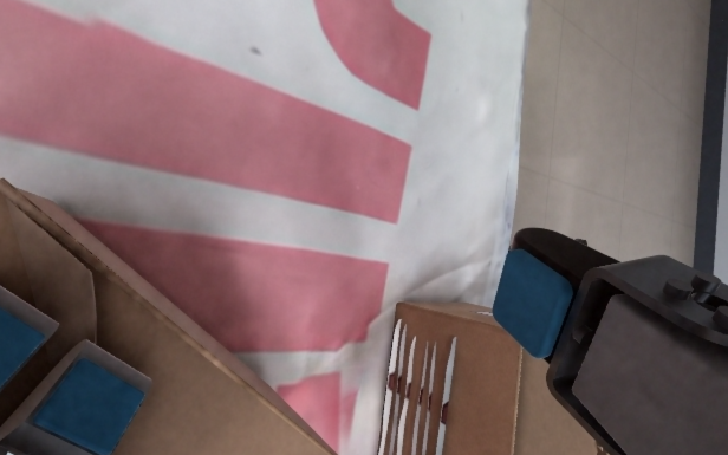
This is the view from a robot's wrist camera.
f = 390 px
So is the thin white strip at 398,443 further from the camera than 15 centimetres, would you say? Answer yes or no. yes
The spot at pixel 247,112 further away than the spot at pixel 508,168? Answer yes or no. no
How far away from the viewer does the spot at pixel 20,49 sit (cm)? Round it. Don't use digits. twenty-three centimetres
How far away does the spot at pixel 111,325 sit from the point where this was shot (cm)? Round it. Don't use digits. fourteen centimetres
